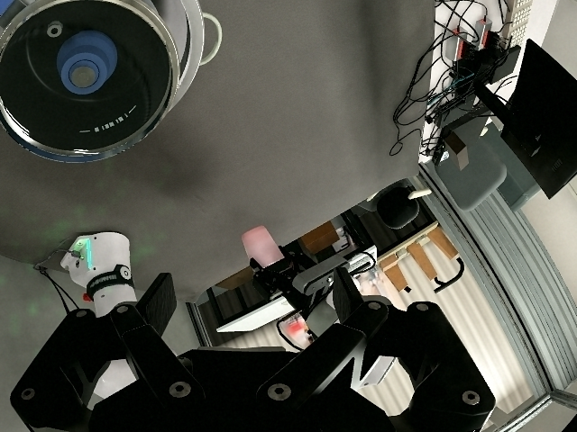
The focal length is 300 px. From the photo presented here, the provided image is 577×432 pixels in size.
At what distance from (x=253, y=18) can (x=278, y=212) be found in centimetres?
67.4

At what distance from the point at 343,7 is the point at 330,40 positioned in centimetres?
7.3

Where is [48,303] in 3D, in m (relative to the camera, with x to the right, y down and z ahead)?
(-0.669, 0.245, 0.623)

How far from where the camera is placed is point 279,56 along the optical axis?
495mm

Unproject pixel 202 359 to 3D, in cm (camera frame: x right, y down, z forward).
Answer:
(-2.7, 4.6, 8.5)

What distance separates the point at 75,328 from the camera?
0.291 ft

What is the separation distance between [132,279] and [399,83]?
2.781 ft

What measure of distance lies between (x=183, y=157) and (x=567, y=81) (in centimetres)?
90.1

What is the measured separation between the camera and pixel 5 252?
20.54 inches

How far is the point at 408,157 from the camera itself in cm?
108.7

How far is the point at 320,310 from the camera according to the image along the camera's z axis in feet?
1.699

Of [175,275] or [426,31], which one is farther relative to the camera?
[175,275]

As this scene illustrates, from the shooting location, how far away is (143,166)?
570 millimetres

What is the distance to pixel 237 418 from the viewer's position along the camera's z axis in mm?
63

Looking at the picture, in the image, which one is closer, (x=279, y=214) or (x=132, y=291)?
(x=132, y=291)

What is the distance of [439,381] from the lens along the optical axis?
0.067 metres

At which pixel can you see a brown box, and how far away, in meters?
[461, 159], 1.034 meters

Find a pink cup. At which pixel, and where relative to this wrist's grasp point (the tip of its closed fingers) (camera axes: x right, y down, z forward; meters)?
[255,238], offset (-0.050, 0.014, 0.470)

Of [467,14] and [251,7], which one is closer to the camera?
[251,7]
